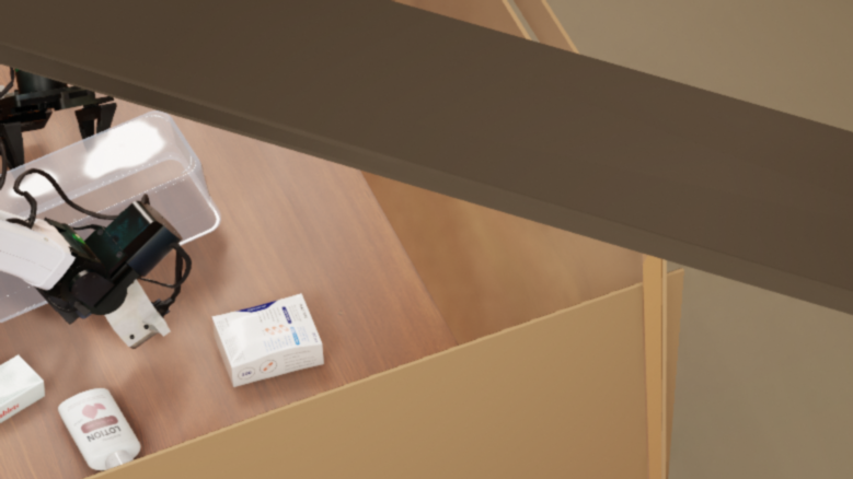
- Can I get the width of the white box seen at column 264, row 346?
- Approx. 0.11 m
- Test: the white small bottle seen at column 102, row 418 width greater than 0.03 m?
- Yes
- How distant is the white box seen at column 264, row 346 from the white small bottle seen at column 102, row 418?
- Approx. 0.20 m
